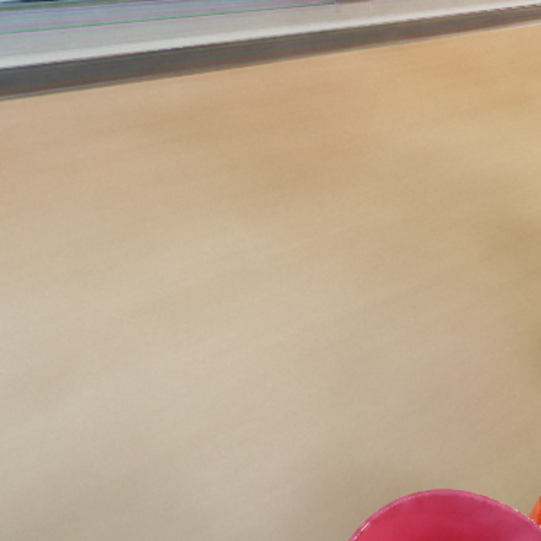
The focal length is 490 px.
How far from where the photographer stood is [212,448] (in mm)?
268

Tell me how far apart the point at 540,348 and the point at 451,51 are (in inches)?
18.58

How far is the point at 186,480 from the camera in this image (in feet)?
0.84

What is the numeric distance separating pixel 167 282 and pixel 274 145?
182mm

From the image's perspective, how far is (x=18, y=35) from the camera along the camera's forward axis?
45.0cm

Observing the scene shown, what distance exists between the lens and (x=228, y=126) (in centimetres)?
46.0

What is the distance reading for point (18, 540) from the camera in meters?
0.24

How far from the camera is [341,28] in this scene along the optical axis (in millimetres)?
589

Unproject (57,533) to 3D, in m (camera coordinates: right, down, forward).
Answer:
(-0.094, 0.115, 0.241)

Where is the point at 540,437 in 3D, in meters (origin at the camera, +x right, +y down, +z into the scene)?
(0.157, 0.094, 0.282)

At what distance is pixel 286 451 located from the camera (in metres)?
0.27

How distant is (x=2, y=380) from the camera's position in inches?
11.20

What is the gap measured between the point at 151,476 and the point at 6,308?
0.462 feet

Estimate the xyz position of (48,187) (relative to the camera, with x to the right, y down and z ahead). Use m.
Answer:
(-0.170, -0.067, 0.386)

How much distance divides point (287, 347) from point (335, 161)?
0.665 ft

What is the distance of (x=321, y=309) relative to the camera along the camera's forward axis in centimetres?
32.9

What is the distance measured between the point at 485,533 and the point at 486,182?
0.36m
